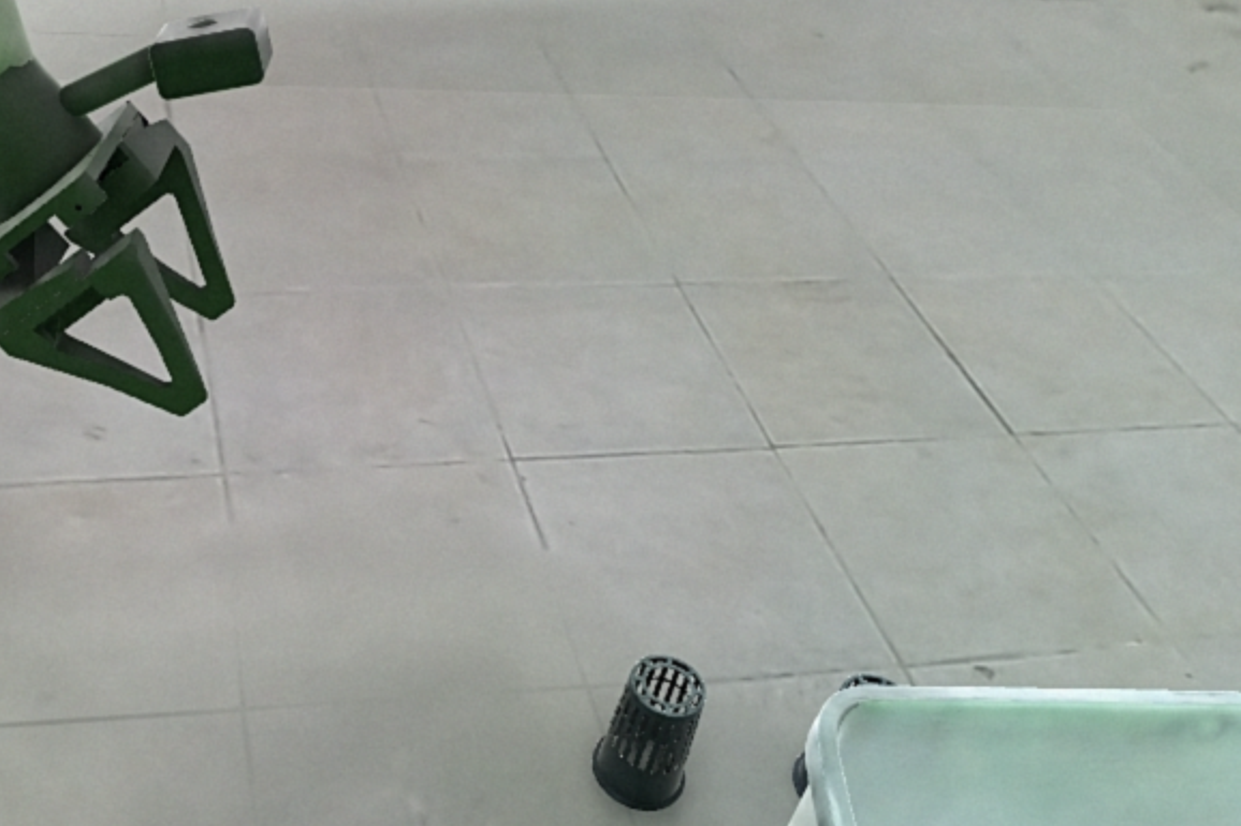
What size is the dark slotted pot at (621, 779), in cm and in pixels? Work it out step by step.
Physical size ≈ 12.8 cm
Edge pixels: (622, 804), (688, 665)
Size in the image = √((688 - 622)² + (804 - 665)²) = 154 px
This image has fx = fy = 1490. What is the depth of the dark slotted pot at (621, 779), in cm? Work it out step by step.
Depth = focal length · physical size / size in the image = 1490 · 12.8 / 154 = 123.8 cm
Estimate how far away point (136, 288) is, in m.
0.558
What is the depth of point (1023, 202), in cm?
217.2
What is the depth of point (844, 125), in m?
2.296
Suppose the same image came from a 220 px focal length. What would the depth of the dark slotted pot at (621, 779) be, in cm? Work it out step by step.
Depth = focal length · physical size / size in the image = 220 · 12.8 / 154 = 18.3 cm
